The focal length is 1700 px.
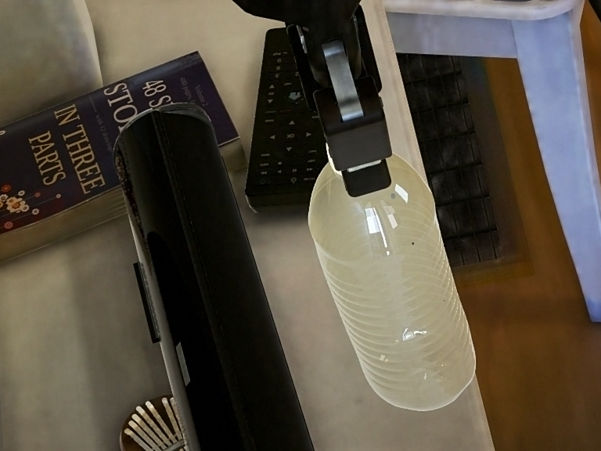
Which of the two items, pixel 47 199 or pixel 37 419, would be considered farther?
pixel 47 199

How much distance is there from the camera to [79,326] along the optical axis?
1.094m

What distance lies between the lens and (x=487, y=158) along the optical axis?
198.1 cm

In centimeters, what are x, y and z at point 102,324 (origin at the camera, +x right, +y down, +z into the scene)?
(-12.8, 6.4, 109.1)

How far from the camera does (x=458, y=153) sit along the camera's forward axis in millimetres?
2018

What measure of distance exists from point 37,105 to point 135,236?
20.5cm

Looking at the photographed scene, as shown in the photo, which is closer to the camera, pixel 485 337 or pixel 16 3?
pixel 16 3

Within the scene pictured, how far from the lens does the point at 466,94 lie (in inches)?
81.07

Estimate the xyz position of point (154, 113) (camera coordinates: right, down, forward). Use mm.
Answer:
(-93, -72, 1083)

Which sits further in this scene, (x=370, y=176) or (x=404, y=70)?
(x=404, y=70)

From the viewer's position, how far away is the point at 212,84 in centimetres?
117.7

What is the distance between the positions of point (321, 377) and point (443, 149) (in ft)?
3.364

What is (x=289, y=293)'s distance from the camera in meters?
1.078

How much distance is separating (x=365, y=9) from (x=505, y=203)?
725 mm

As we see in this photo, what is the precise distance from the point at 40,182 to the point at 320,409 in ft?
0.881

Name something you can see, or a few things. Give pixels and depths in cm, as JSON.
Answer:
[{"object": "clear plastic bottle", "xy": [407, 313], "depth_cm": 87.1}, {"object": "black soundbar", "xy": [185, 196], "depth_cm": 103.4}, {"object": "white chair", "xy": [443, 25], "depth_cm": 153.1}]

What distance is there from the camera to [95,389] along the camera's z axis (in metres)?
1.057

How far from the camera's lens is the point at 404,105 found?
1.171 metres
